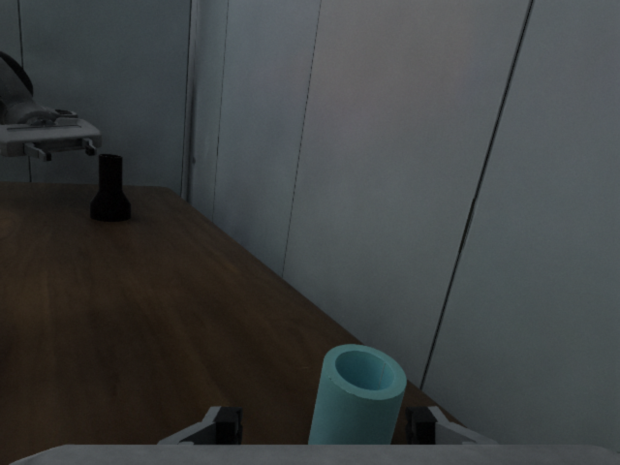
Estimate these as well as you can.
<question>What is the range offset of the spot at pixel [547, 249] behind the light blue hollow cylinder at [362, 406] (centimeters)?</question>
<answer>around 8.8 centimetres</answer>
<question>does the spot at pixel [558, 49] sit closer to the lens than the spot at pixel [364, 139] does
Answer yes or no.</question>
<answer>yes</answer>
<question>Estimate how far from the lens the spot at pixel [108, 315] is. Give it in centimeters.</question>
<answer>around 42.2 centimetres</answer>
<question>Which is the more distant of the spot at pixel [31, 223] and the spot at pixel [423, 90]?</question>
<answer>the spot at pixel [31, 223]</answer>
